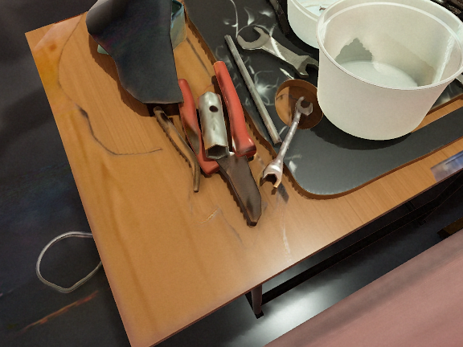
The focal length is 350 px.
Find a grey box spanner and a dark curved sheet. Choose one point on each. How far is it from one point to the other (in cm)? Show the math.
Grey box spanner: at (217, 139), depth ≈ 38.8 cm
Dark curved sheet: at (147, 47), depth ≈ 43.8 cm
Offset across the image ≈ 14.9 cm
Depth offset = 43.8 - 38.8 = 5.0 cm
Total distance = √(offset across the image² + depth offset²) = √(14.9² + 5.0²) = 15.7 cm
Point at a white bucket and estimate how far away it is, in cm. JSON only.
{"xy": [375, 91], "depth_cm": 33.9}
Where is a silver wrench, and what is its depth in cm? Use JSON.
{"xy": [266, 39], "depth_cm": 48.1}
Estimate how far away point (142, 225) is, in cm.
39.1
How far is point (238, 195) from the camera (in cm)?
38.7
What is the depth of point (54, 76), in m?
0.481
